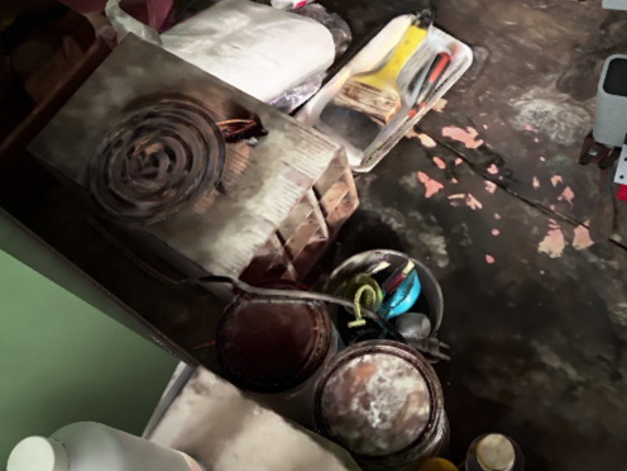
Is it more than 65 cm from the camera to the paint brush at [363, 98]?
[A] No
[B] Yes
[B]
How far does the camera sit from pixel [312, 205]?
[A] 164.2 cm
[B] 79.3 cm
[B]
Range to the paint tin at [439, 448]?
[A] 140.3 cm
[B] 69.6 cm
[B]
